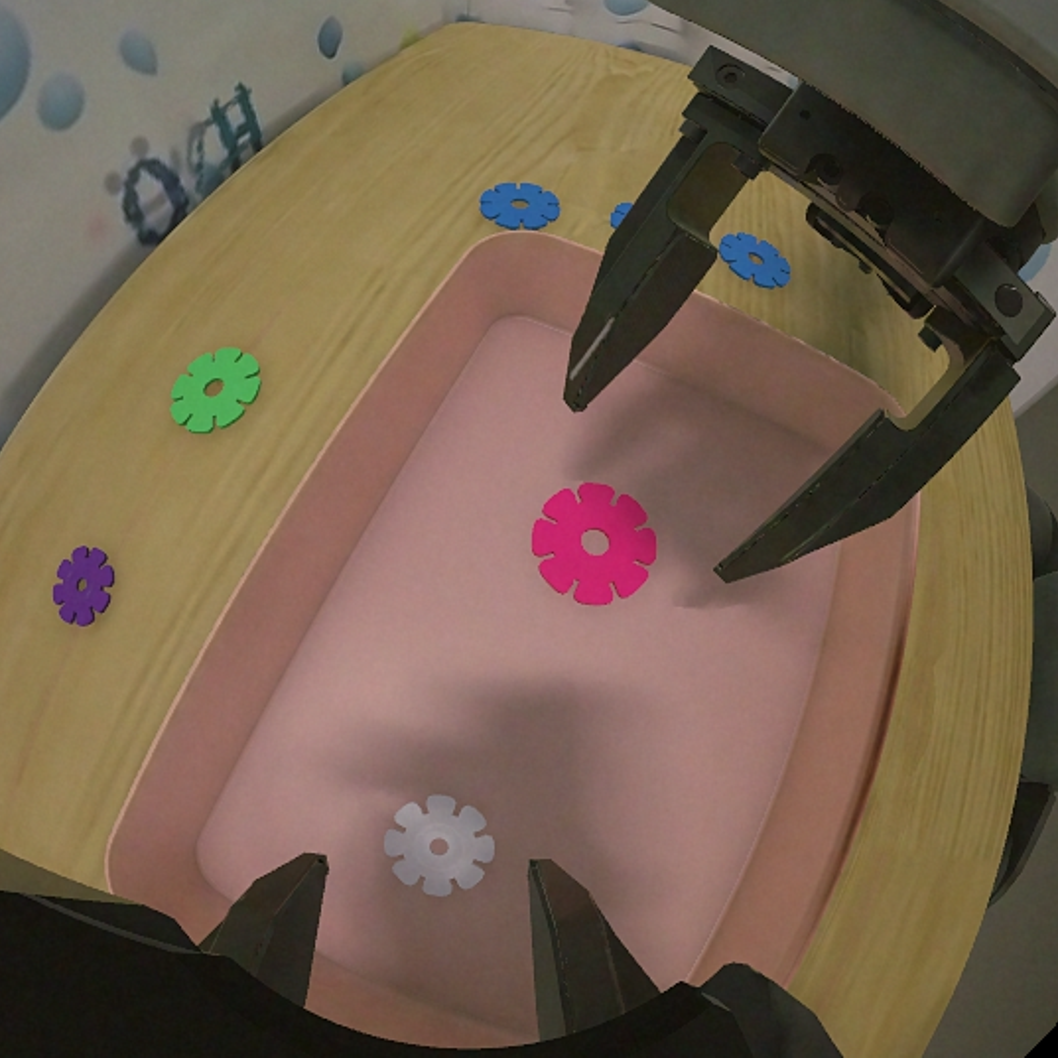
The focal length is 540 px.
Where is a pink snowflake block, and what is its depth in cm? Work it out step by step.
Location: (613, 519)
Edge pixels: (542, 518), (647, 571)
Size in pixels = sqrt((647 - 542)^2 + (571 - 518)^2) = 118 px
Actual size ≈ 3.9 cm
Depth = focal length * actual size / size in pixels = 540 * 3.9 / 118 = 17.8 cm
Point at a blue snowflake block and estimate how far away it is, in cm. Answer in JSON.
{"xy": [773, 263], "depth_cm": 23.9}
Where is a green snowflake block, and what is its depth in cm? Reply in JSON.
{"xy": [241, 367], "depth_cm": 20.3}
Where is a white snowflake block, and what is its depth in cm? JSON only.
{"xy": [412, 865], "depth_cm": 12.9}
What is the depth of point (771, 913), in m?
0.11
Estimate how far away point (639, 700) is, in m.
0.15
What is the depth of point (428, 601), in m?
0.17
